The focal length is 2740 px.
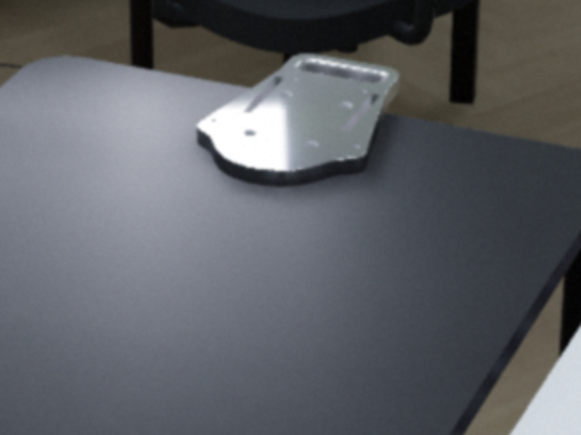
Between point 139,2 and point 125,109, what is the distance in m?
0.30

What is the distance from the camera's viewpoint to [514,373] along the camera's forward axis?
12.912 feet

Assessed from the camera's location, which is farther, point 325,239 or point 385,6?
point 385,6

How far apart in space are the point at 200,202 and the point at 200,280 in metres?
0.16

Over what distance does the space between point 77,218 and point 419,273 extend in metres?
0.36

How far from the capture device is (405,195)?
2.84 metres

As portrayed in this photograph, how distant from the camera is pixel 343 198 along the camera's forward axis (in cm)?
283.6

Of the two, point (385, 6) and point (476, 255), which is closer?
point (476, 255)

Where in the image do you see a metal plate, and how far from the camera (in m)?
[316,120], 2.950 m

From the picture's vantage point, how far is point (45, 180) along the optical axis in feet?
9.40

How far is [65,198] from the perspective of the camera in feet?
9.29

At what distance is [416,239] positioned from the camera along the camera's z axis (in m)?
2.76

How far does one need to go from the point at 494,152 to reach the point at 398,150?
103 millimetres

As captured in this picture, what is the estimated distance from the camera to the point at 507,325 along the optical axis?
261.3 centimetres

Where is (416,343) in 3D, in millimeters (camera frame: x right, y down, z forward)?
(118, 119, 2583)

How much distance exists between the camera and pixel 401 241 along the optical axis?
9.044 feet

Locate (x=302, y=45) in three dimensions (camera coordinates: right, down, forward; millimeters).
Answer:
(16, -242, 3871)
